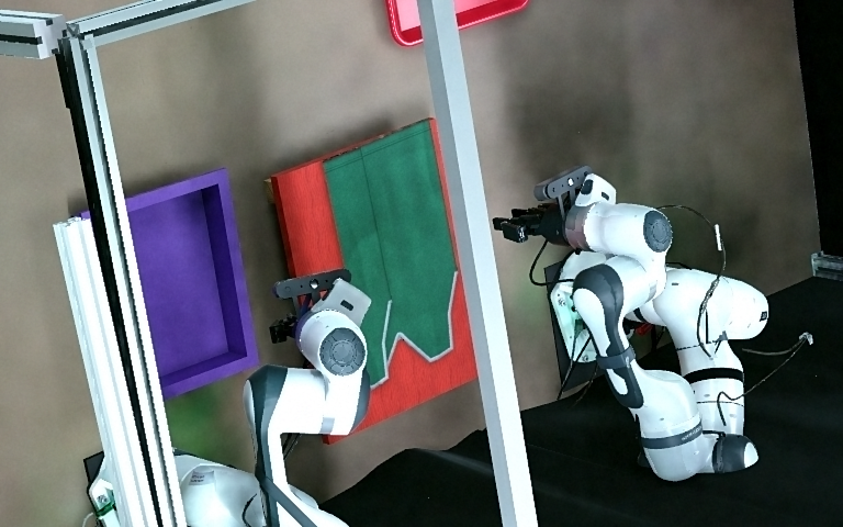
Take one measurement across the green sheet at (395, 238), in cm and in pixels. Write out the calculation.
Actual size ~ 40.9 cm
Edge pixels: (375, 139), (420, 355)
Apparent size = sqrt((420 - 375)**2 + (355 - 139)**2) = 221 px
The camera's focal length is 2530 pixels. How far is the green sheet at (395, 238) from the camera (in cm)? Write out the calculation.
Depth = focal length * actual size / apparent size = 2530 * 40.9 / 221 = 468.2 cm
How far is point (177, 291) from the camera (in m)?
4.294
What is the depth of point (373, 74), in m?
4.513
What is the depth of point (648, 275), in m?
4.270
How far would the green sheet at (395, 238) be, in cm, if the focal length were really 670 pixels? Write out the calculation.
Depth = focal length * actual size / apparent size = 670 * 40.9 / 221 = 124.0 cm
